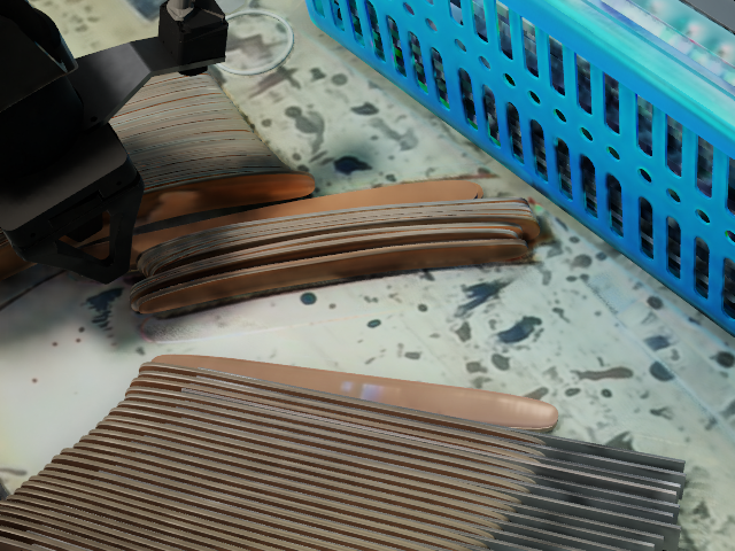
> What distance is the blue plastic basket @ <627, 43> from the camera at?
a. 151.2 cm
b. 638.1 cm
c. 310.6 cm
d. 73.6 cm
d.
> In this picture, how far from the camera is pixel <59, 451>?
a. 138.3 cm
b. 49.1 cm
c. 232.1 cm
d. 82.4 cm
d.
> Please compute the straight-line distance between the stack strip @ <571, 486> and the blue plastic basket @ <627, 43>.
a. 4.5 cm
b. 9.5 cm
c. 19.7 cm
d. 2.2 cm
c.
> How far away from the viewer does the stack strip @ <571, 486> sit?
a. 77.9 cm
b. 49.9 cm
a.
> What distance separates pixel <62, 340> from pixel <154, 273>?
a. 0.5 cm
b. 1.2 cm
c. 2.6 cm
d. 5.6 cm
d.
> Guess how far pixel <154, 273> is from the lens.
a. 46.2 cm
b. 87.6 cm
b.
